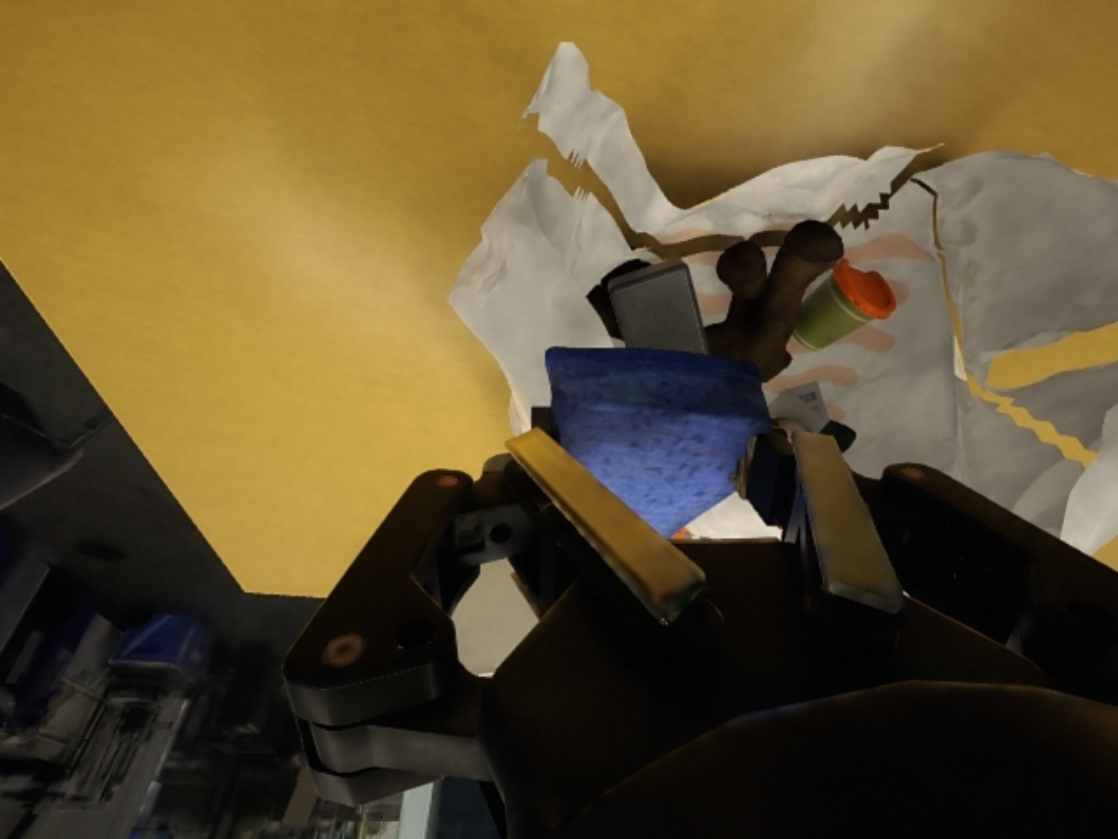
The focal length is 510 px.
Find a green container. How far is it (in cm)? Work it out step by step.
Location: (828, 322)
Opposite edges: (800, 342), (848, 299)
Size in the image = √((848 - 800)² + (342 - 299)²) = 64 px
Physical size ≈ 4.5 cm
Distance = focal length × physical size / size in the image = 510 × 4.5 / 64 = 35.9 cm
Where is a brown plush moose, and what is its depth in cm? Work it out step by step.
Location: (767, 322)
Opposite edges: (716, 264), (801, 306)
Size in the image = √((801 - 716)² + (306 - 264)²) = 95 px
Physical size ≈ 6.4 cm
Distance = focal length × physical size / size in the image = 510 × 6.4 / 95 = 34.4 cm
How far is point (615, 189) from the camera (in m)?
0.268
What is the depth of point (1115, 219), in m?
0.257
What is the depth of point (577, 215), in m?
0.257
